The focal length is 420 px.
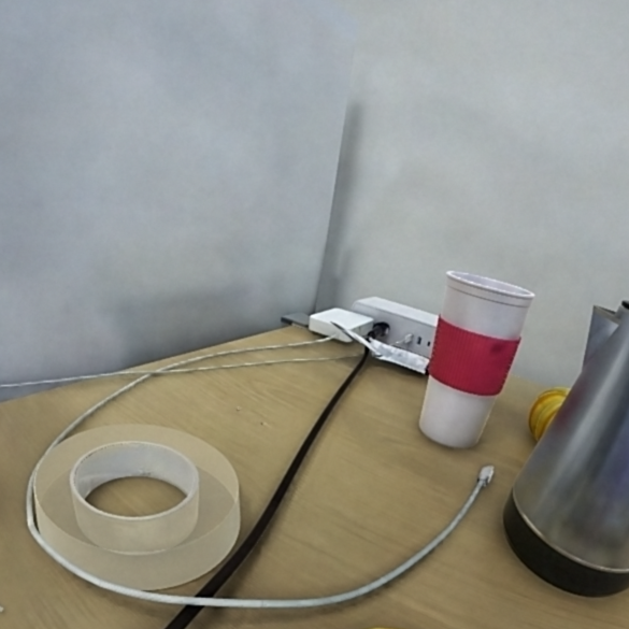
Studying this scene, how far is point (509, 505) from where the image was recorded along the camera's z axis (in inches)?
10.54

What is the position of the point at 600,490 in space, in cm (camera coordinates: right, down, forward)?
(17.5, 10.5, 19.6)

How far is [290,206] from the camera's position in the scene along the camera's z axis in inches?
25.83

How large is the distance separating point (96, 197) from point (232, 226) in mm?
214

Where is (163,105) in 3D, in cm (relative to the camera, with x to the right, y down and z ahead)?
(-16.7, -23.6, 40.8)

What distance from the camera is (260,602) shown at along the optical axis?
165mm

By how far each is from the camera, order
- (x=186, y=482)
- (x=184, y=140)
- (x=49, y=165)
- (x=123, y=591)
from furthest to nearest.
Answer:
(x=184, y=140)
(x=49, y=165)
(x=186, y=482)
(x=123, y=591)

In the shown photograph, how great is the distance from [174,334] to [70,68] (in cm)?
34.3

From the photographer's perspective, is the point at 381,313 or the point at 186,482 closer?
the point at 186,482

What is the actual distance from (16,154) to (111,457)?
0.910 ft

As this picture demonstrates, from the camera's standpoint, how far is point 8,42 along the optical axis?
0.240m

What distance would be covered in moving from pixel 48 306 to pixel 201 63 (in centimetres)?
33.1

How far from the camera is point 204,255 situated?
20.76 inches

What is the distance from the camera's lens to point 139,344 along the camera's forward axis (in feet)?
1.542

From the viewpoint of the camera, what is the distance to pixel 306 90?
60.9 cm

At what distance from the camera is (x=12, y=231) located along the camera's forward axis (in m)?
0.306

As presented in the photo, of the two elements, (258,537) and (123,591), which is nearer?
(123,591)

